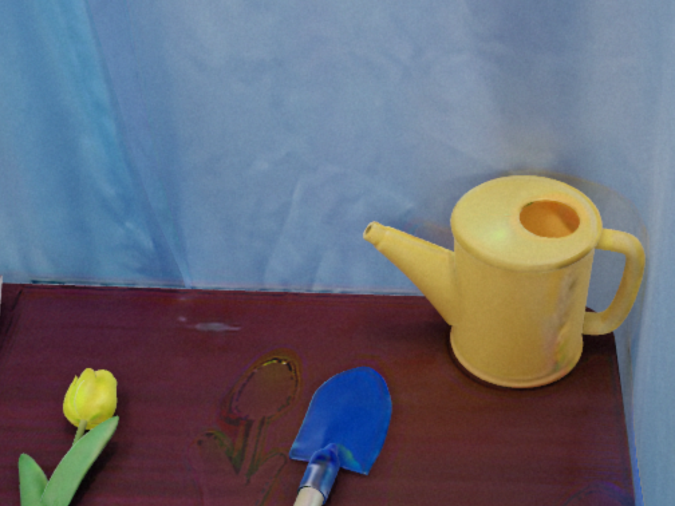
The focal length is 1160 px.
Can you tell how far the blue trowel seen at column 354, row 437 is from the camera (mm)?
785 millimetres
what depth is the yellow watering can seen at column 502, row 340 at
Report lengths in mm.
790 millimetres
how far away is point column 580, row 293 from the camera in this shot
Report lengths in mm.
780 millimetres
Point column 201, row 327 is how far from the camera (mm)?
877 millimetres
